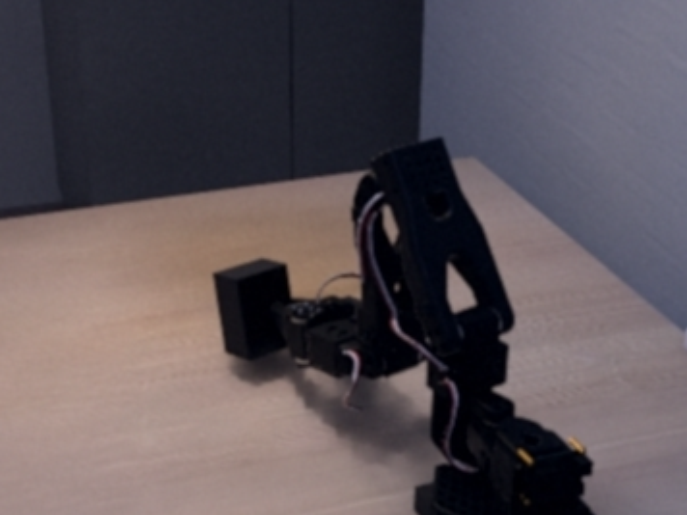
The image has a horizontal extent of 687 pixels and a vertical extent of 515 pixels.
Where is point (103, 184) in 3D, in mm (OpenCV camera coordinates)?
(-508, -155, 2959)

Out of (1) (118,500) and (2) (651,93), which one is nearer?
(1) (118,500)

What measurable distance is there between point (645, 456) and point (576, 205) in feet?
1.686

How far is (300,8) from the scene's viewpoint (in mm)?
2962

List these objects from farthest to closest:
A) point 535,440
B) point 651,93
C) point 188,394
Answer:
point 651,93
point 188,394
point 535,440

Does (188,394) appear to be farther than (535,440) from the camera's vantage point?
Yes

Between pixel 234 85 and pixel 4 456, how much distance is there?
2.006 m

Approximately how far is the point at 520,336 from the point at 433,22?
0.719 m

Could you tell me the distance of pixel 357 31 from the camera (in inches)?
119.33

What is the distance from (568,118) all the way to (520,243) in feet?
0.615

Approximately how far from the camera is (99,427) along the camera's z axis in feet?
3.532

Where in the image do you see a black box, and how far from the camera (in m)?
(255, 330), 1.168 m

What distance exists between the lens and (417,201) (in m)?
0.934

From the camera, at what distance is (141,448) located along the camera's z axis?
3.444 feet

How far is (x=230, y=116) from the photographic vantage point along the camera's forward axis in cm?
300.3

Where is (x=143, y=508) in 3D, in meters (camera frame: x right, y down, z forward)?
(-0.141, 0.177, 0.979)

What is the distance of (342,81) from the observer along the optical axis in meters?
3.065

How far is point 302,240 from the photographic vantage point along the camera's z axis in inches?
55.19
